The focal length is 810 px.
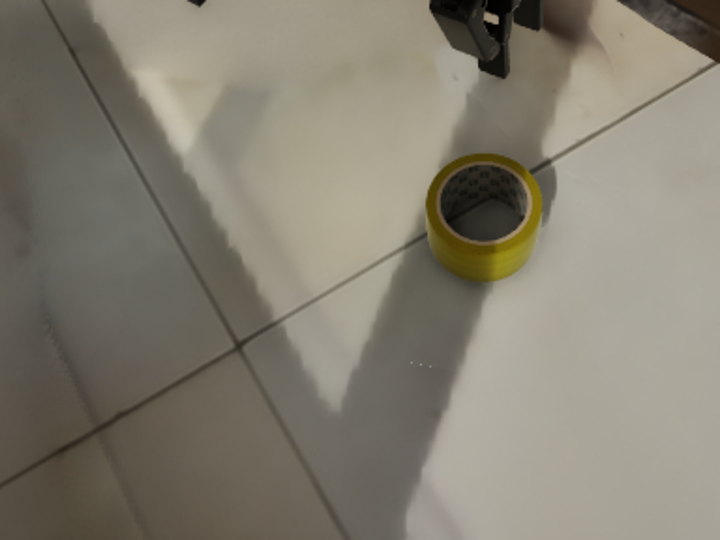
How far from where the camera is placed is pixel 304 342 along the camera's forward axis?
2.277 ft

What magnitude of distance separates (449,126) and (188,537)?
427 mm

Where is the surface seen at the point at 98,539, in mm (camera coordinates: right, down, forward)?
(-205, 211, 646)

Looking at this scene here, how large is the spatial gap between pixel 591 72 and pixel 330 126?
257 millimetres

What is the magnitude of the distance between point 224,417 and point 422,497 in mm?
176

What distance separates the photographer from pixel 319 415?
666 millimetres

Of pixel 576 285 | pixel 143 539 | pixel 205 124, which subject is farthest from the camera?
pixel 205 124

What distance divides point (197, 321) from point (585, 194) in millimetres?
362

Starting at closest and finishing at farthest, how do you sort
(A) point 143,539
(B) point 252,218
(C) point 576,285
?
(A) point 143,539
(C) point 576,285
(B) point 252,218

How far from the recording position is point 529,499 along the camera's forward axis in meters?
0.618

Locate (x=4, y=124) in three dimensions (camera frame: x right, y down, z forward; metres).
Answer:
(-0.354, -0.145, 0.829)

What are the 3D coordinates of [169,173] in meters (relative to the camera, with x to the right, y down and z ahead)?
(-0.181, -0.092, 0.782)

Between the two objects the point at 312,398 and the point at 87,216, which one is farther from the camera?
the point at 87,216

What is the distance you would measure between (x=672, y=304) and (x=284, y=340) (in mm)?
329

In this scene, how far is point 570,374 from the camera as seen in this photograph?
65.5cm

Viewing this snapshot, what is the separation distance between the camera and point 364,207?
0.742 metres

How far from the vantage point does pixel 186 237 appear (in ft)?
2.462

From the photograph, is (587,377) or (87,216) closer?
(587,377)

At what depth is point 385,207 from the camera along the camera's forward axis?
0.739m

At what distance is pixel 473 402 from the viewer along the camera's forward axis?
2.149 feet

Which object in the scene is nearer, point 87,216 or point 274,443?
point 274,443

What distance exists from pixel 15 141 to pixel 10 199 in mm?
66

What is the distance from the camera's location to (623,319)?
66.9 cm
